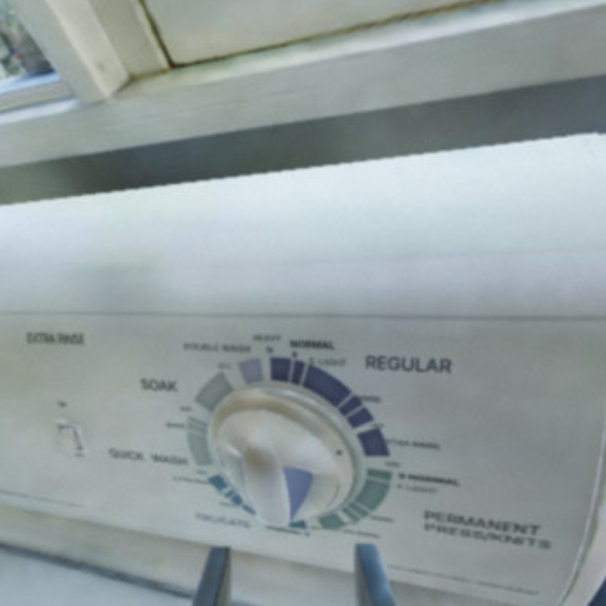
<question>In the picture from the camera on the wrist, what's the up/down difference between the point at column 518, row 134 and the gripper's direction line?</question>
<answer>222 millimeters up.</answer>
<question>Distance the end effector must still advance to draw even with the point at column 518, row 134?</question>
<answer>187 millimeters.</answer>
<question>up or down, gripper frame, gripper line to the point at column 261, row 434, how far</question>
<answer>37 millimeters up.</answer>
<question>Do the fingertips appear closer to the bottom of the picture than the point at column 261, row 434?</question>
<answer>Yes.</answer>
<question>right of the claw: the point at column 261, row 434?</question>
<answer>No.</answer>
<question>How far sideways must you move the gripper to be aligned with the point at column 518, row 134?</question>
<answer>198 millimeters right.</answer>
